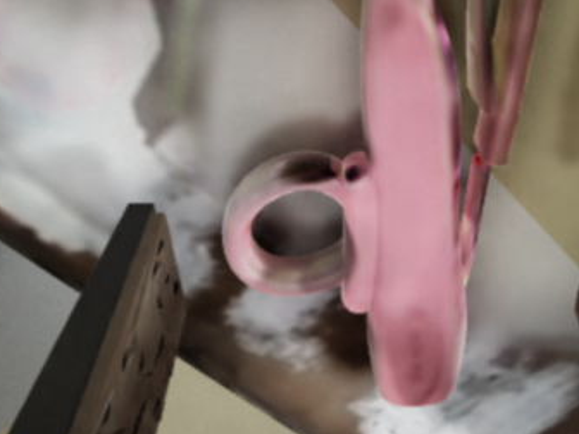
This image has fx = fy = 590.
**The surface at column 373, row 66 is it farther from camera than the surface at column 123, row 333?**
Yes

**is the surface at column 9, row 336 nearer to camera compared to the pink thread snips located at column 400, row 255**
No

**What depth would a depth sensor at the camera report for the surface at column 498, row 0?**
About 10.7 centimetres from the camera.

**The surface at column 302, row 154 closer than 30 centimetres to the lens?**
Yes

**At what distance from the camera does the surface at column 554, row 90 appear?**
11.5 centimetres or so.

**How far does the surface at column 564, row 45 lie from the point of view of this shot?**
About 11.1 centimetres from the camera.

